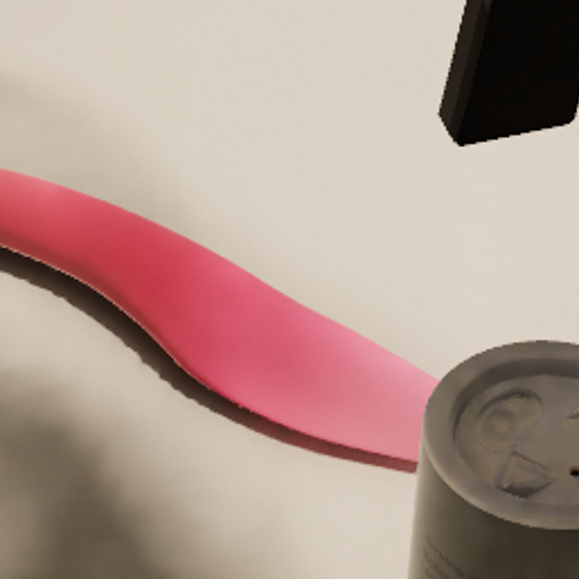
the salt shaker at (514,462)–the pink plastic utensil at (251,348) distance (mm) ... 132
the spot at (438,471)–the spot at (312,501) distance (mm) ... 115
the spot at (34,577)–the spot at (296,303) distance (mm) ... 79
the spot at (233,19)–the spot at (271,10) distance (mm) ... 8
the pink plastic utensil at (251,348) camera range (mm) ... 809
